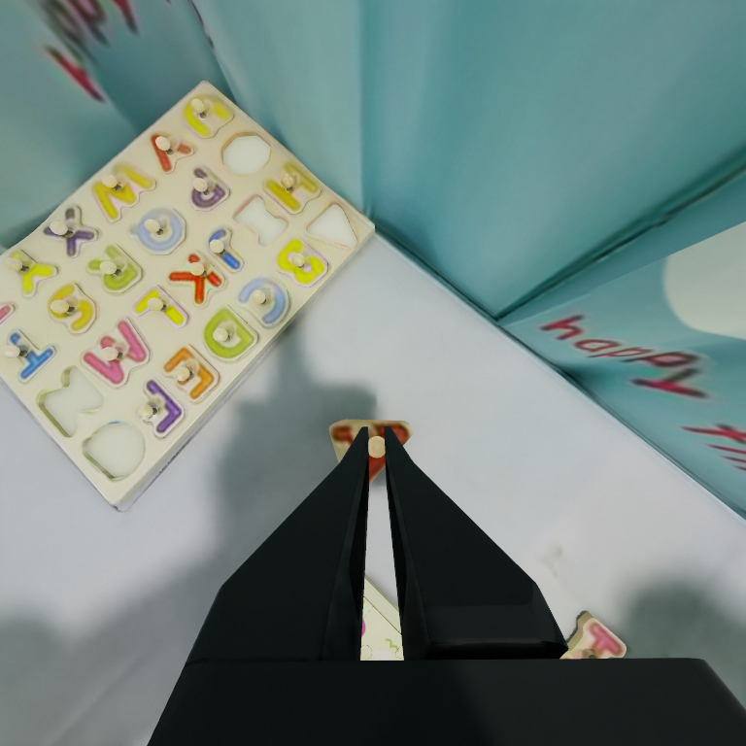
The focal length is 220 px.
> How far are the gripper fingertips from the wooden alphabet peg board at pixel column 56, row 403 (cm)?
25.2
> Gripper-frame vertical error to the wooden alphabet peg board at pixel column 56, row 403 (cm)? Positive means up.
-2.1
